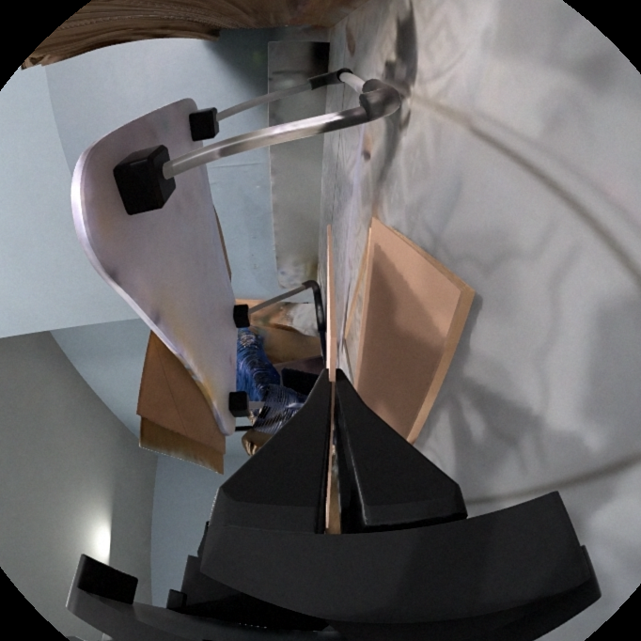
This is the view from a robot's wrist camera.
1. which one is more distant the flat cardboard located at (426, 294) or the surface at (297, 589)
flat cardboard located at (426, 294)
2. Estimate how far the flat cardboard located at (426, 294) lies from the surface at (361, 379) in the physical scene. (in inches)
7.1
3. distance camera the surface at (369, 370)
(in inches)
10.6
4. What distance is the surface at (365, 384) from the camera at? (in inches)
11.4
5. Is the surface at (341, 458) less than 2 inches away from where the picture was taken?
no
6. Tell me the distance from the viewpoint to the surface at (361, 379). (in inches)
12.0
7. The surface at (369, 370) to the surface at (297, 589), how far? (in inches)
9.7
